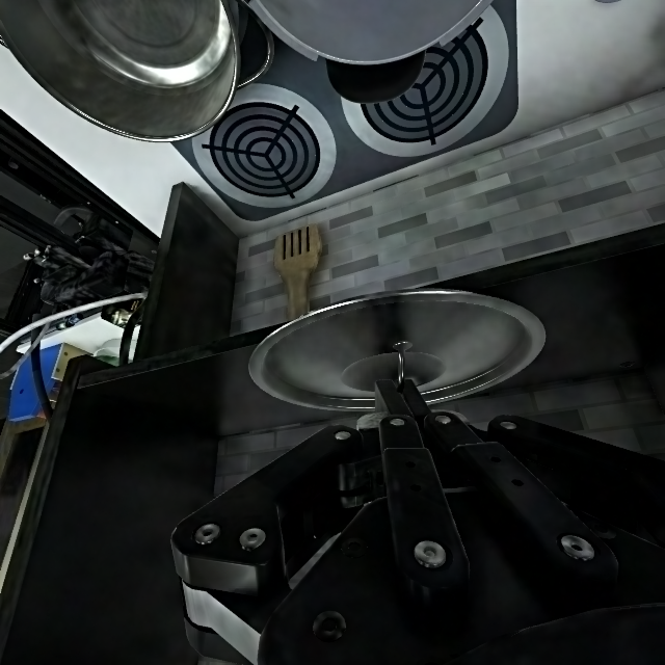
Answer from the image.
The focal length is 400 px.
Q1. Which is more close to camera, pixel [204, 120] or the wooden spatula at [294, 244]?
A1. pixel [204, 120]

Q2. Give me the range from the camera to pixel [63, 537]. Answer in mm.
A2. 201

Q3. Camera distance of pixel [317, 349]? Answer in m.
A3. 0.15

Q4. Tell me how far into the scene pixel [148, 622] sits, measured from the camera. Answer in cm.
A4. 23

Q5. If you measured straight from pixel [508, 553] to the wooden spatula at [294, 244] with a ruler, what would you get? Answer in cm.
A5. 32

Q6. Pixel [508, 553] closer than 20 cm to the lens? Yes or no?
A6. yes

